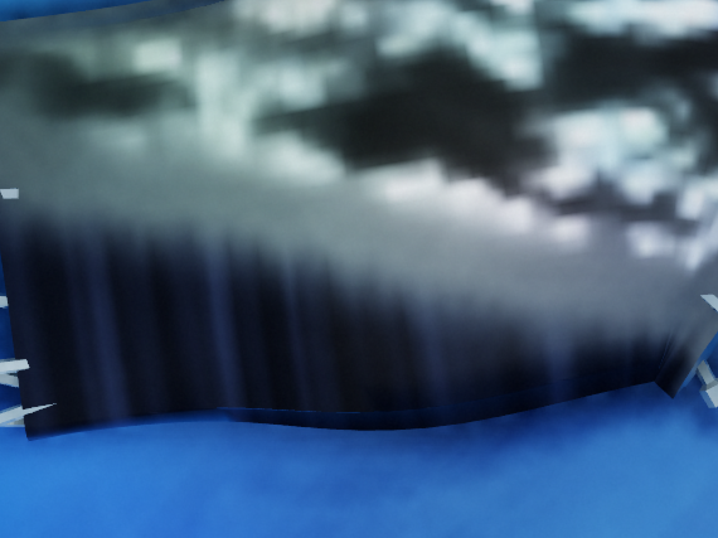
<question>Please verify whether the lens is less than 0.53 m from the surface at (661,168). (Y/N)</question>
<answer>Y</answer>
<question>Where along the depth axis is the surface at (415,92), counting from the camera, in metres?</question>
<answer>About 0.300 m.</answer>
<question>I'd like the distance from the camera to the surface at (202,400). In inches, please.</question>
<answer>12.5 in.</answer>
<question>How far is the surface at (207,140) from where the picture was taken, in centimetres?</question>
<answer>Maybe 30.8 cm.</answer>
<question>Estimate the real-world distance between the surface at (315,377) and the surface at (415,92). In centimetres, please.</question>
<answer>Approximately 6.1 cm.</answer>
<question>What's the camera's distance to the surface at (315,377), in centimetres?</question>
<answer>30.9 cm, roughly.</answer>
